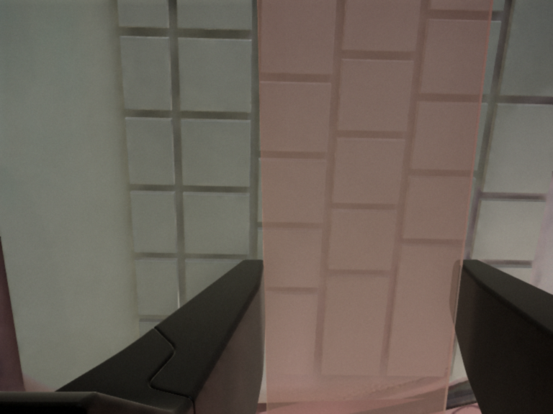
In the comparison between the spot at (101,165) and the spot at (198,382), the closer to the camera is the spot at (198,382).
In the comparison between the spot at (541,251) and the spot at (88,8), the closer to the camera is the spot at (88,8).
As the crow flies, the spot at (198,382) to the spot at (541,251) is 113mm.
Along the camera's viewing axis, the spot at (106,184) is 139mm out.
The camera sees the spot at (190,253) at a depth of 144mm.
